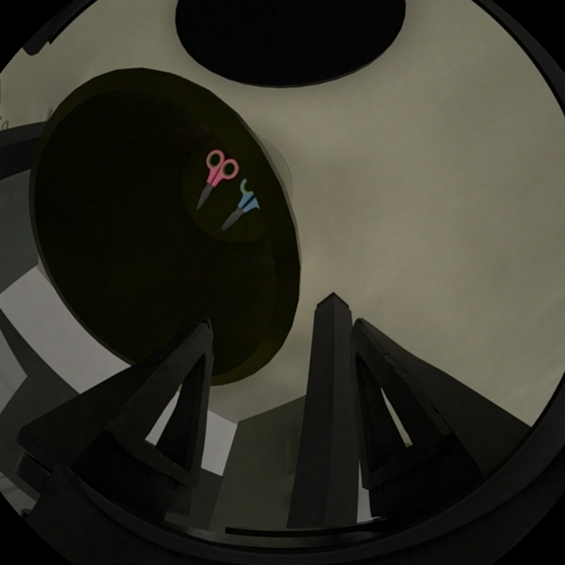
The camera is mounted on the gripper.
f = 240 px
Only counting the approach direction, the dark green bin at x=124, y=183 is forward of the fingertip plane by 0.232 m.
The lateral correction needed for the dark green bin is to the left.
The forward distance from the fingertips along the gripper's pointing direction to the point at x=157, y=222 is 0.289 m.
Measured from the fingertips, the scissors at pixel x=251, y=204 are 0.351 m away.
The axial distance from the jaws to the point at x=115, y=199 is 0.216 m.
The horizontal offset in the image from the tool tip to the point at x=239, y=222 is 0.082 m left.
